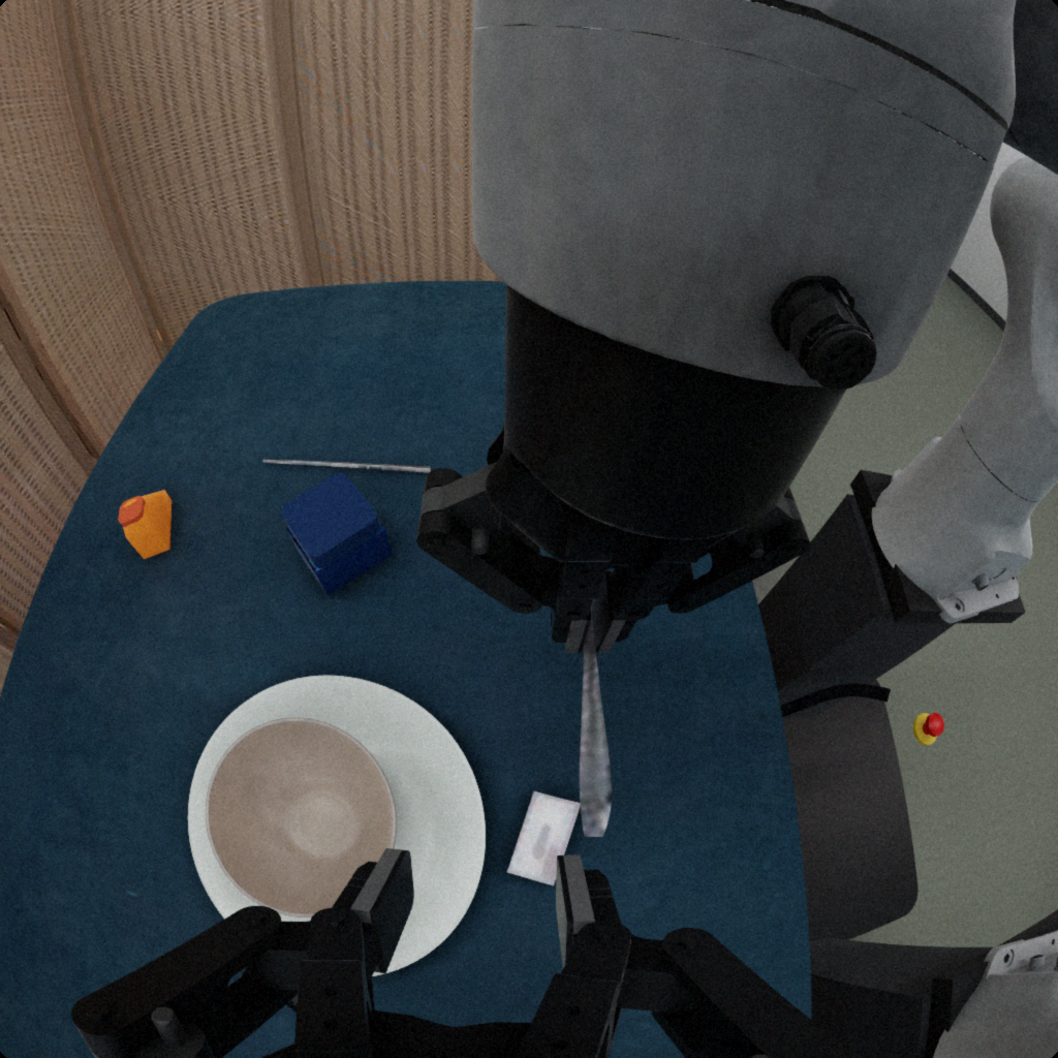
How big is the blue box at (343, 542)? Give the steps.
Physical span ≈ 8.0 cm
Edge pixels: (310, 488), (363, 573)
Span in the image = sqrt((363 - 310)^2 + (573 - 488)^2) = 100 px
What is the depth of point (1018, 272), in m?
0.220
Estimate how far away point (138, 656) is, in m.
0.335
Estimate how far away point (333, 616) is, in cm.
37.4
